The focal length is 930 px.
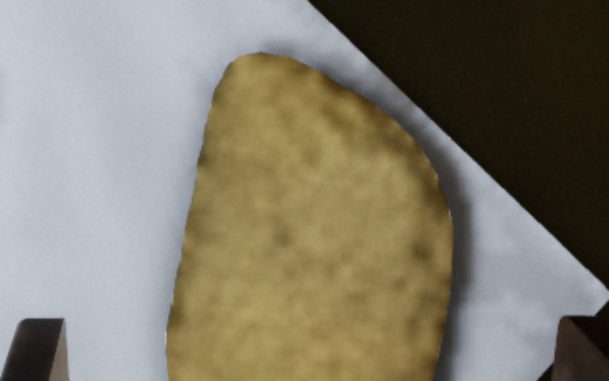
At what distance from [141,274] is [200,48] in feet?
0.184

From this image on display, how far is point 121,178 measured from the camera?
21.7 cm

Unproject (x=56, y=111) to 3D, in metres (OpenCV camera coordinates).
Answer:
(-0.059, -0.019, 0.216)

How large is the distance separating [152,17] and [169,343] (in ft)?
0.256

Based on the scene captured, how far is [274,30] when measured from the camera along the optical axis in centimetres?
22.6

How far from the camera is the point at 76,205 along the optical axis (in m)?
0.214

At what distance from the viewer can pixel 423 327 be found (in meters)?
0.216

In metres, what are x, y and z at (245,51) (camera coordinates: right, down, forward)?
(-0.014, -0.033, 0.224)

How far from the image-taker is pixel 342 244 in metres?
0.215

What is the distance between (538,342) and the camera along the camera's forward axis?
8.87 inches

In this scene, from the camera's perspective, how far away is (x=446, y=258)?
219mm

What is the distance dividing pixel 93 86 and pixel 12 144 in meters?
0.024

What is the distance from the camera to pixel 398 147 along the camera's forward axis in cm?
22.1

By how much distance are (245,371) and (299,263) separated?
2.8 cm

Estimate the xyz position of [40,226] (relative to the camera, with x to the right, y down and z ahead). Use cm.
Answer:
(-6.2, 0.8, 21.2)

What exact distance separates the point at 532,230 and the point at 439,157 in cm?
2.8

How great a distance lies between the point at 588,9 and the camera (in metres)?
0.239

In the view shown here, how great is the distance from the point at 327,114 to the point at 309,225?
0.086ft
